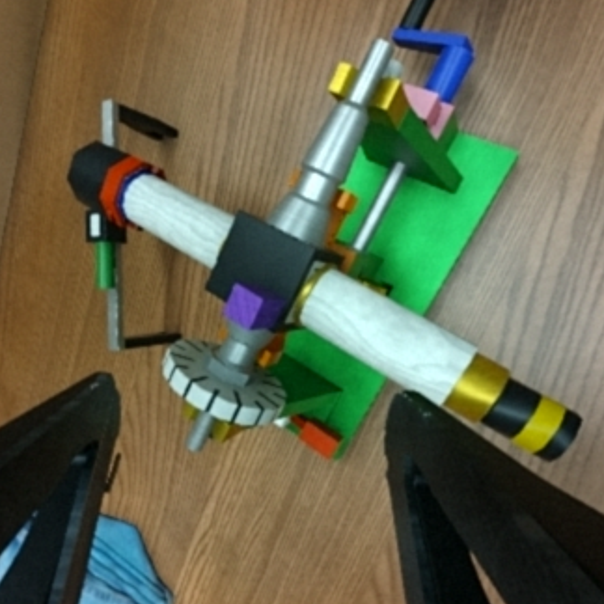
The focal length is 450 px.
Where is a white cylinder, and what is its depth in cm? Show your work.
Location: (360, 323)
Edges: (304, 288), (497, 398)
Apparent span = sqrt((497 - 304)^2 + (398 - 288)^2) = 222 px
Real span ≈ 8.3 cm
Distance from the camera = focal length * real span / apparent span = 450 * 8.3 / 222 = 16.8 cm
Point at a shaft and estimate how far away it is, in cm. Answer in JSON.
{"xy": [252, 248], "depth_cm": 19.6}
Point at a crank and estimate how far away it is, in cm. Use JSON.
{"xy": [444, 81], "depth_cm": 26.6}
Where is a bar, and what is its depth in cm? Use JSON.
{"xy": [101, 239], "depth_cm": 35.4}
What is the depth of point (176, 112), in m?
0.43
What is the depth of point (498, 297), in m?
0.31
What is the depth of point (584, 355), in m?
0.29
